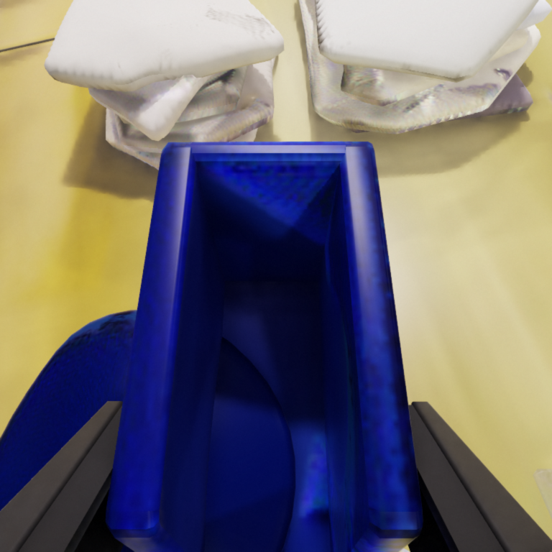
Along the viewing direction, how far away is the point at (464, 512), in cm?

8 cm

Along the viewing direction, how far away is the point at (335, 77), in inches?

15 in

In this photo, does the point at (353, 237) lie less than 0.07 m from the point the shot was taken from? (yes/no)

no

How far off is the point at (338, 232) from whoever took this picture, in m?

0.14 m

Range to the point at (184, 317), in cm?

12 cm

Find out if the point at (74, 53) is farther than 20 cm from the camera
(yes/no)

yes

